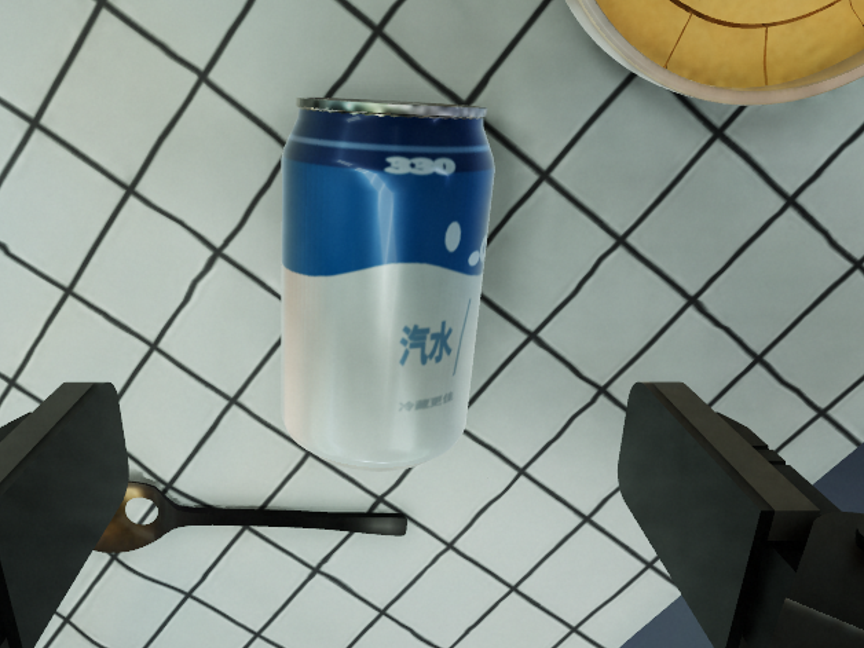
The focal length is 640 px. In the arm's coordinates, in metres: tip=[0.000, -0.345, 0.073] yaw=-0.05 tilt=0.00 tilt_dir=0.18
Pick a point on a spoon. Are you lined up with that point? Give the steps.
Spoon: pixel (128, 537)
Spot straight below the gripper: (371, 304)
Error right in the image ≈ -0.102 m
Error up in the image ≈ -0.122 m
Image right, in the arm's axes = (cos(yaw), sin(yaw)) = (cos(-0.05), sin(-0.05)) = (0.999, -0.050)
Image up, in the arm's axes = (-sin(yaw), cos(yaw)) = (0.050, 0.999)
Move = error right × image right + error up × image up = -0.102 × (0.999, -0.050) + (-0.122) × (0.050, 0.999) = (-0.108, -0.117) m
Goal = tip + move = (0.000, -0.345) + (-0.108, -0.117) = (-0.108, -0.462) m
Length of the move = √((-0.108)² + (-0.117)²) = 0.159 m
Lined up (within 0.02 m)? 0.159 ≥ 0.02, so no
